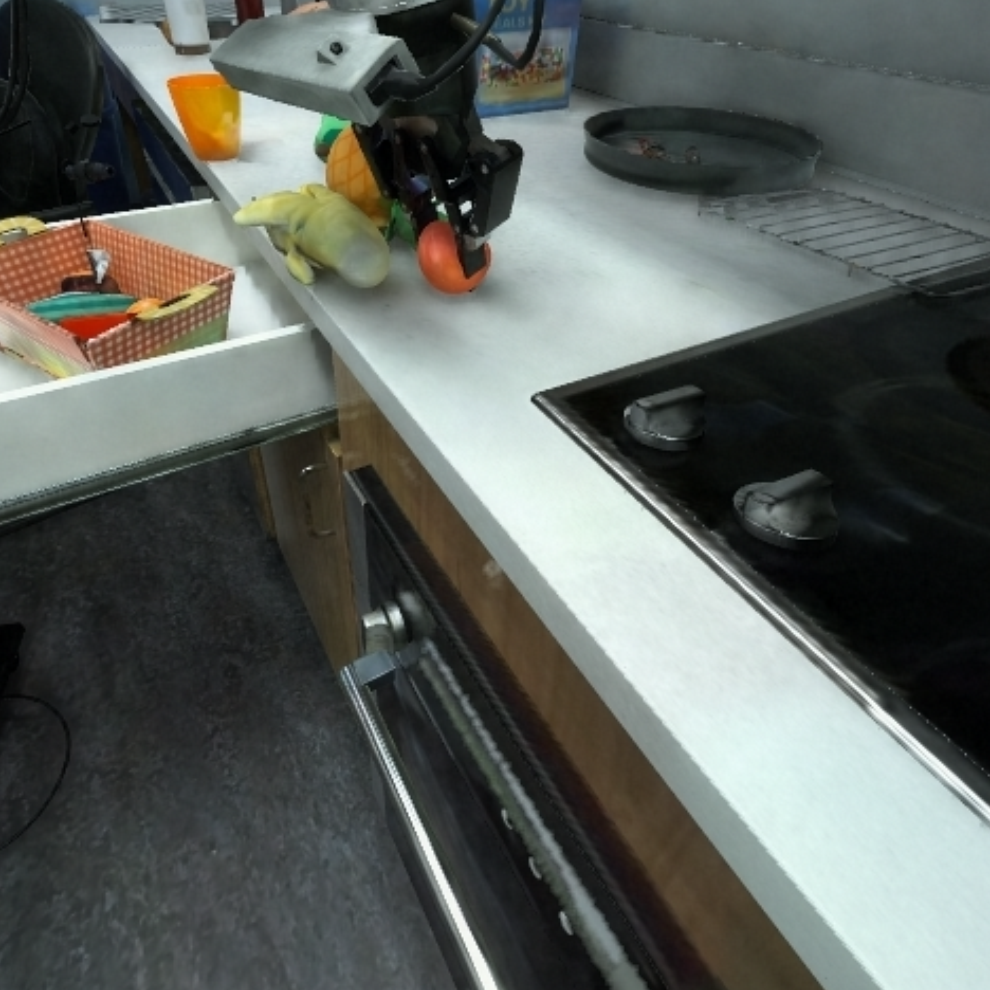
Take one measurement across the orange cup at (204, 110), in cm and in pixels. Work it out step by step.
Real size ≈ 10.3 cm
Edge pixels: (204, 74), (204, 160)
Apparent size = 160 - 74 = 86 px
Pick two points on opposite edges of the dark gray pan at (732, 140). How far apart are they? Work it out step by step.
Real size ≈ 23.5 cm
Edge pixels: (584, 142), (816, 161)
Apparent size = √((816 - 584)² + (161 - 142)²) = 233 px
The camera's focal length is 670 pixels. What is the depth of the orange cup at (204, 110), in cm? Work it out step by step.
Distance from the camera = focal length × real size / apparent size = 670 × 10.3 / 86 = 80.2 cm
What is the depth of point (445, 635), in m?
0.43
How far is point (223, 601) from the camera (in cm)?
135.4
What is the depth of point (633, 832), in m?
0.33
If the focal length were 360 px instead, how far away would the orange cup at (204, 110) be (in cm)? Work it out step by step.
Distance from the camera = focal length × real size / apparent size = 360 × 10.3 / 86 = 43.1 cm
